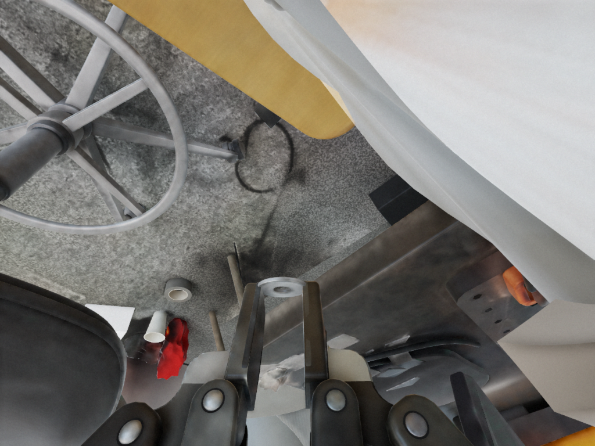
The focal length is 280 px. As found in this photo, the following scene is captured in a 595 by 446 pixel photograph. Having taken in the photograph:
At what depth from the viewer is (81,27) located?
64.0cm

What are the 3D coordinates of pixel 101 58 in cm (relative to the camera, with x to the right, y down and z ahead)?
(-39.8, -33.5, 56.5)

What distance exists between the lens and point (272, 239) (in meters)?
1.16

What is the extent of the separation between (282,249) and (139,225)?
61.4 centimetres

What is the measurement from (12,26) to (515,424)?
1248 mm

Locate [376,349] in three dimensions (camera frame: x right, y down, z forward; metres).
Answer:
(0.065, 0.103, 0.226)

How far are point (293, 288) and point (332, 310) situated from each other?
0.08m

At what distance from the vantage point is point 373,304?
0.18 m

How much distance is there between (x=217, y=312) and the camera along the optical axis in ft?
4.72

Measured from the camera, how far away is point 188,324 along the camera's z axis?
1.47 m

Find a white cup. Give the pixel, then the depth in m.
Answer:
[158,318], 1.321 m

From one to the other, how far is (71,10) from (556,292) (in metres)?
0.64

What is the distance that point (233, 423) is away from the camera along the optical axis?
67 millimetres

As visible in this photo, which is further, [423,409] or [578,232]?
[423,409]

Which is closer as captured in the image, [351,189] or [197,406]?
[197,406]

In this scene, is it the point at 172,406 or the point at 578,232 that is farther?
the point at 172,406

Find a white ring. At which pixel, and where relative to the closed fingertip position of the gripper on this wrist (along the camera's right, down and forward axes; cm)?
[288,281], offset (0.3, -1.0, -1.4)

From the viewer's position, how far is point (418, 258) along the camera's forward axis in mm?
158

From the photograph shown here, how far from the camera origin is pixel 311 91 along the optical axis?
15.5cm

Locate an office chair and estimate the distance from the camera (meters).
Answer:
[58, 130], 0.531 meters
